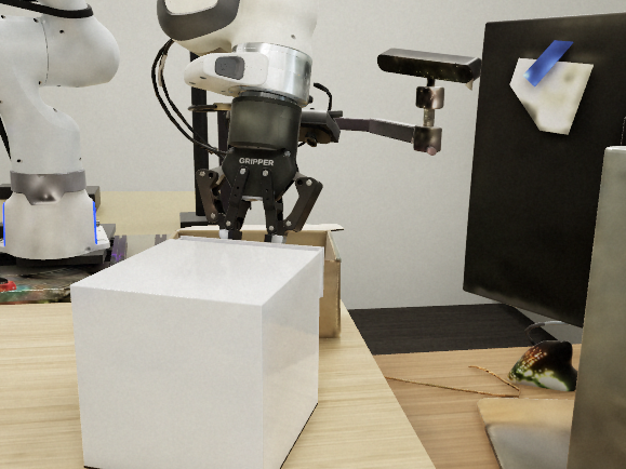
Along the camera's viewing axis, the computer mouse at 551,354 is 88.6 cm out.
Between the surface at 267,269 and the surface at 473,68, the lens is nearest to the surface at 267,269.
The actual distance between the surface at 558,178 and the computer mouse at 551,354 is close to 31.5 cm.
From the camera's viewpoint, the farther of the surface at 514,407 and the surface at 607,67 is the surface at 514,407.
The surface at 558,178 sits 68.0 cm from the camera.
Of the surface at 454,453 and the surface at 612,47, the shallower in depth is the surface at 612,47.
